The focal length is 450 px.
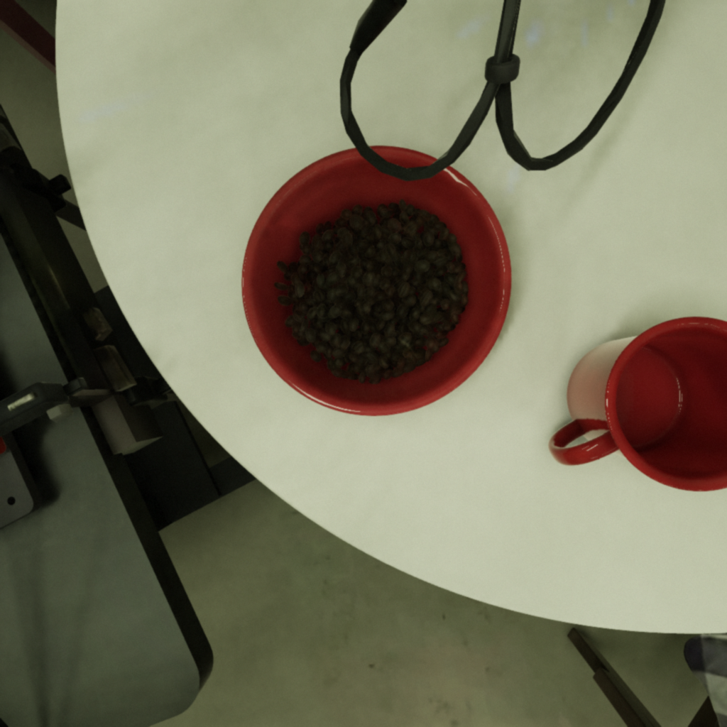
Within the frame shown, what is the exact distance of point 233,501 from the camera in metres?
1.11

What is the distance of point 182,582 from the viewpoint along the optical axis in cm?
111.9

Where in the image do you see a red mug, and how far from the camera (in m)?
(671,406), 0.314 m

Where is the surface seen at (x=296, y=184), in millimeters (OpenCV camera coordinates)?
(-41, -111, 281)

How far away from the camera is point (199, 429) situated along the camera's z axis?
3.694 ft

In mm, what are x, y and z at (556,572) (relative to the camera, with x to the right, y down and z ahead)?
(137, 148, 322)

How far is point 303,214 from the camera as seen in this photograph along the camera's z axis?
0.990 feet

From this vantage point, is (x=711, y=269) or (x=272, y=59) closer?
(x=711, y=269)

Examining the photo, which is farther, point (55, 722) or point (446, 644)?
point (446, 644)

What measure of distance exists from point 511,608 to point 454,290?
0.752 feet

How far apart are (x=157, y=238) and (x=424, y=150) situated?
0.714 ft

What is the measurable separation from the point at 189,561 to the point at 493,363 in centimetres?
106.4

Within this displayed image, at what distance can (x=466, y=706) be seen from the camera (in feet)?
3.43

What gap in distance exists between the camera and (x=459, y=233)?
0.30m

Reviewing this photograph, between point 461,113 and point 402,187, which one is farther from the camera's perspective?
point 461,113

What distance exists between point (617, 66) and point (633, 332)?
192 mm

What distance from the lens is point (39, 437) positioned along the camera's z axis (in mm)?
330

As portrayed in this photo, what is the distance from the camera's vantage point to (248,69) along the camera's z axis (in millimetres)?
354
